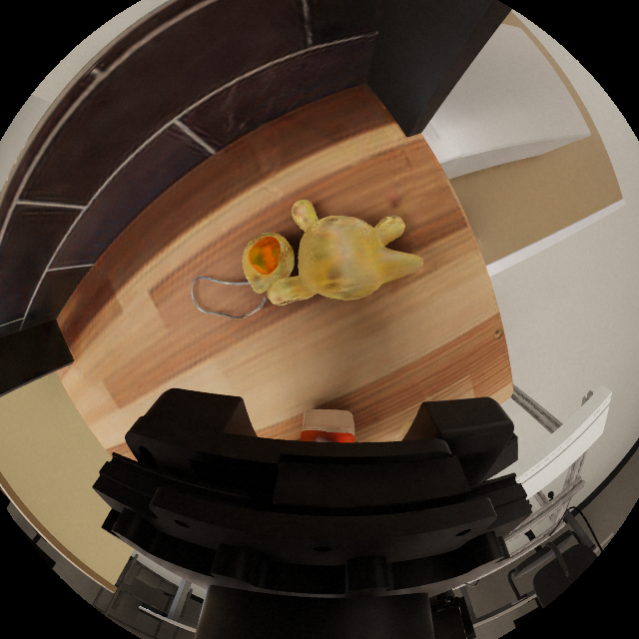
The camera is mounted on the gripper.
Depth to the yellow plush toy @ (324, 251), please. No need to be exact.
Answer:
10 centimetres
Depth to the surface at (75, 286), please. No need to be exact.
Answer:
14 centimetres
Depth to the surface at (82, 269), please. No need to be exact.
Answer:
13 centimetres
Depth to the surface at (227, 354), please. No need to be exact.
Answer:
15 centimetres
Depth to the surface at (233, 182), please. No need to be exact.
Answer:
12 centimetres
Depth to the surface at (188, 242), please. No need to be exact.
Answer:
13 centimetres
